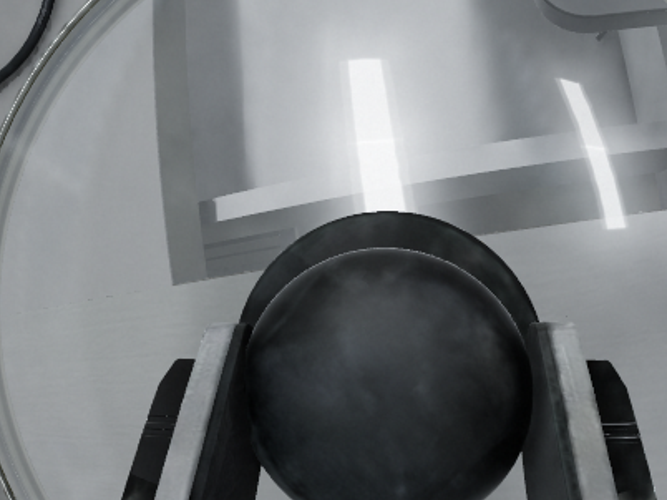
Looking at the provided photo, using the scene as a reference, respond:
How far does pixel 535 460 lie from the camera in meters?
0.07

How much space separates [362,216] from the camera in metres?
0.10

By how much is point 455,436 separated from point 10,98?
409 millimetres

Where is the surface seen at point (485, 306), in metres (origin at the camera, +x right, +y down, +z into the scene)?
(0.021, 0.008, 0.077)

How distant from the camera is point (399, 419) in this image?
74 mm

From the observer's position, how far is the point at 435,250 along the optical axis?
0.10 metres

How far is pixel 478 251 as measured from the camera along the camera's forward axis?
0.10 m

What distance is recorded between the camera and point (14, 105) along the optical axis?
0.446 ft

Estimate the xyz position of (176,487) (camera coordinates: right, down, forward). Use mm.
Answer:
(-20, 29, 65)

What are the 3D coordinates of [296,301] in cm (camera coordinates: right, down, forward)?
(-0.5, 0.7, 8.0)

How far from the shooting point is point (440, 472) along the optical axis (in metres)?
0.07

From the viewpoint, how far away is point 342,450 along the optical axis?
7.6 centimetres

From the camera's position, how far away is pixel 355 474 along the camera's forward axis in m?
0.08

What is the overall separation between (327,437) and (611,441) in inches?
1.55
